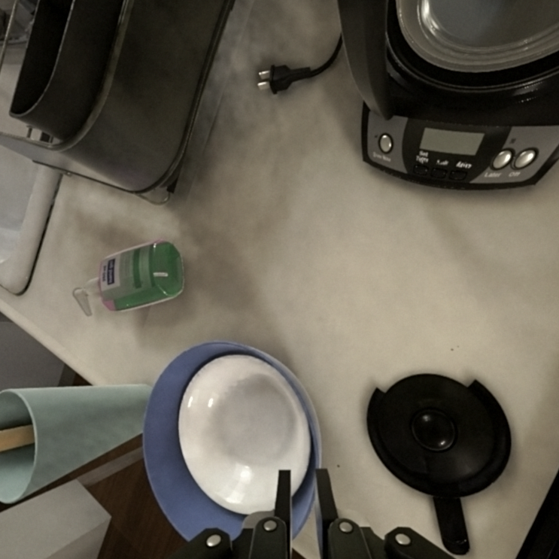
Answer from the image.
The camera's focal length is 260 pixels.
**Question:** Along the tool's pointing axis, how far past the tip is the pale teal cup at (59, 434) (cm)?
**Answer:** 7.5 cm

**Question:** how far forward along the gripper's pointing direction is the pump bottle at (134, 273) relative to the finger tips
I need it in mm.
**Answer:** 148 mm

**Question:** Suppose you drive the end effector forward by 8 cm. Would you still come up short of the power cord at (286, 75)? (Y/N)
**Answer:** Y

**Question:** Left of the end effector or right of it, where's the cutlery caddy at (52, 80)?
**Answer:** Left

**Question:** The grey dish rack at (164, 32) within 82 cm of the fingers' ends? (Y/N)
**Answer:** Y

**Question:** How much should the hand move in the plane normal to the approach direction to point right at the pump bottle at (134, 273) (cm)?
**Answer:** Left 18.6 cm, up 14.9 cm

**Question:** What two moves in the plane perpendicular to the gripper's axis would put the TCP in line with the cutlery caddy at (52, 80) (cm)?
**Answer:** Left 16.8 cm, up 25.3 cm

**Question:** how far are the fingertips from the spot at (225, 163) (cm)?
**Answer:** 33.6 cm

